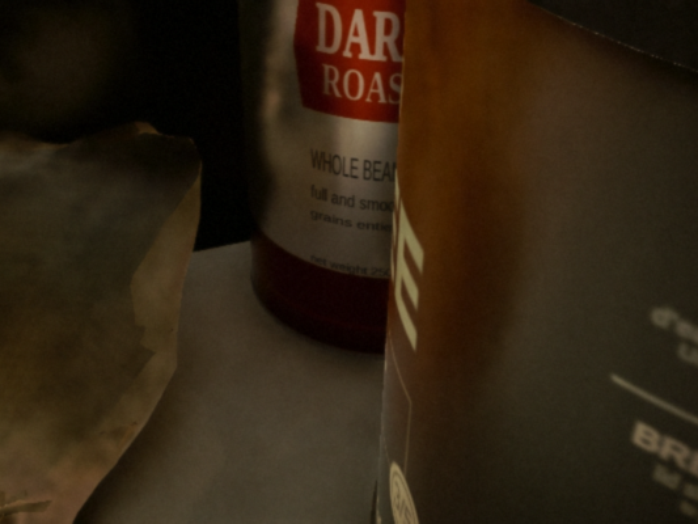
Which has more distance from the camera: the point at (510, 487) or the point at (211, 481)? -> It's the point at (211, 481).
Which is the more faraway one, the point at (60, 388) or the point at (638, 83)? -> The point at (60, 388), by depth.
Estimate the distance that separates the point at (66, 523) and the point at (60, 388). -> ~33 mm
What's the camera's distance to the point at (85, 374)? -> The camera is 214 mm from the point at (85, 374).
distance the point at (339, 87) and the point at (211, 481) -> About 104 mm.
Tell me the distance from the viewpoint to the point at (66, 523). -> That's 219 mm.
